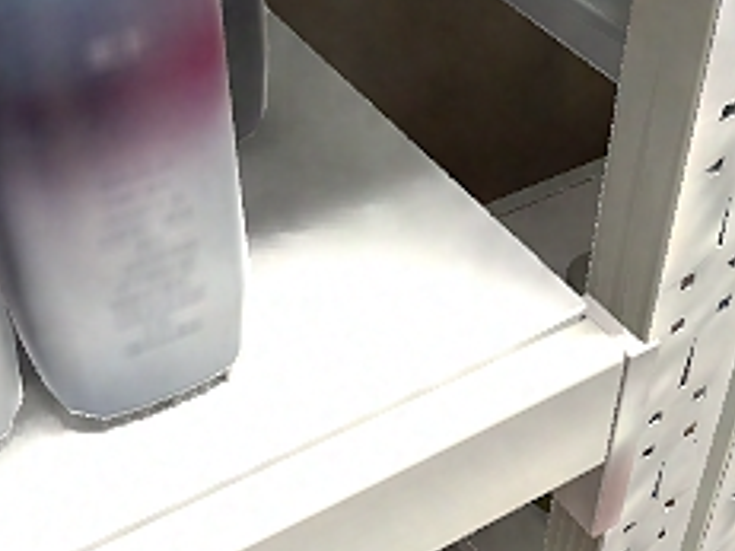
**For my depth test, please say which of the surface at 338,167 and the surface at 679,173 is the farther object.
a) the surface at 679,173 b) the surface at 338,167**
b) the surface at 338,167

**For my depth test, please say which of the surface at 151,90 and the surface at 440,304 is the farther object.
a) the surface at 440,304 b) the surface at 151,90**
a) the surface at 440,304

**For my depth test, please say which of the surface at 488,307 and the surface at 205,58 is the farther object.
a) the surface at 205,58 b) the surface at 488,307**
b) the surface at 488,307

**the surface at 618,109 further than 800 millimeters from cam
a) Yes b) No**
b) No

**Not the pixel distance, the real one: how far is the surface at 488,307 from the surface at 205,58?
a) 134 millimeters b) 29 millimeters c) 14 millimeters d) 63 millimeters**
a) 134 millimeters

